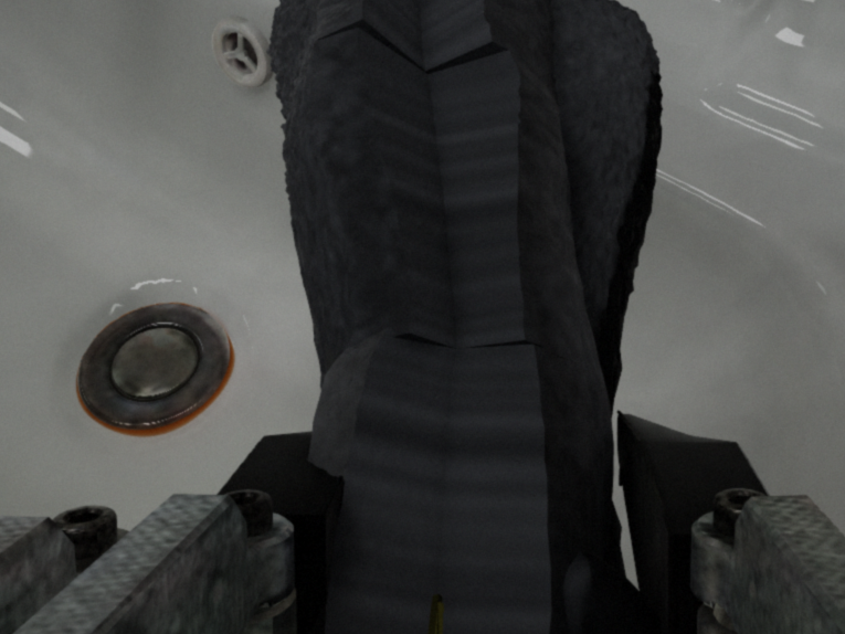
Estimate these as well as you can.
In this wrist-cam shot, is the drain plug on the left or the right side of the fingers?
Left.
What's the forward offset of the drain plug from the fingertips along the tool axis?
~25.4 centimeters.
